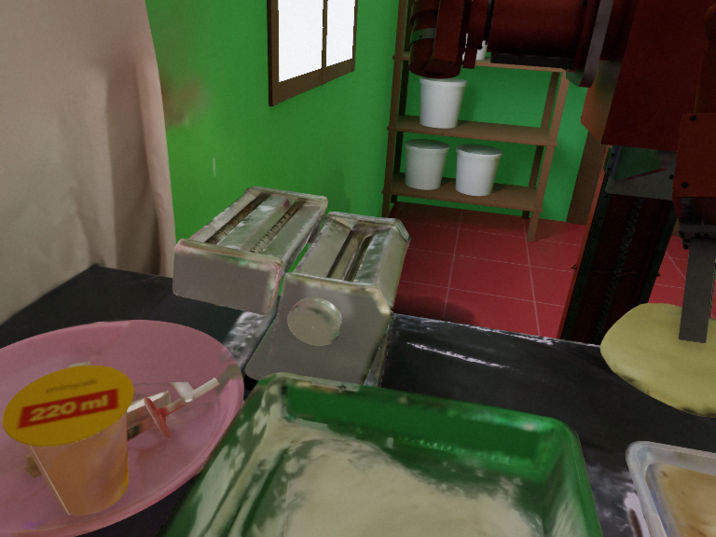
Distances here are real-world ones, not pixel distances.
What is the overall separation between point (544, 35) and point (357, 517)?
0.626m

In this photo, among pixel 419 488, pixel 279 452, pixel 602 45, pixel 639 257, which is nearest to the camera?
pixel 419 488

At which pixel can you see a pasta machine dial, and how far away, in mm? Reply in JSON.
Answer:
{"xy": [309, 314], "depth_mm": 400}

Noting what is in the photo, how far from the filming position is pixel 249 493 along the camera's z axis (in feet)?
1.235

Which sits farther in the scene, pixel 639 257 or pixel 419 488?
pixel 639 257

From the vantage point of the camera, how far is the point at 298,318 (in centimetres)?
40.3

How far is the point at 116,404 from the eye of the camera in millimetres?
330

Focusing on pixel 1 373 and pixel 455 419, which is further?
pixel 1 373

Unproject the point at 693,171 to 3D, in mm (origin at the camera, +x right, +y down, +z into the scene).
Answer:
(274, -80, 427)

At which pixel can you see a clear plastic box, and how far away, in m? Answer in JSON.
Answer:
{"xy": [635, 452], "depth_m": 0.387}

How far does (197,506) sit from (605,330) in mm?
990

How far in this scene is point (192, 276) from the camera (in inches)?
16.94

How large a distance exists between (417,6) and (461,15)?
0.067m

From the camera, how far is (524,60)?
702 millimetres

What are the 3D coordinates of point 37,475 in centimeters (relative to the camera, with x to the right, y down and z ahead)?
(-23.0, 14.8, 37.6)

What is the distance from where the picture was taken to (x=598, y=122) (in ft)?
2.331

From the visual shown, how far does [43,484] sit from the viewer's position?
37.4 centimetres

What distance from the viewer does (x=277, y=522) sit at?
1.170 feet

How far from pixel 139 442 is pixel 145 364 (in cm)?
9.4
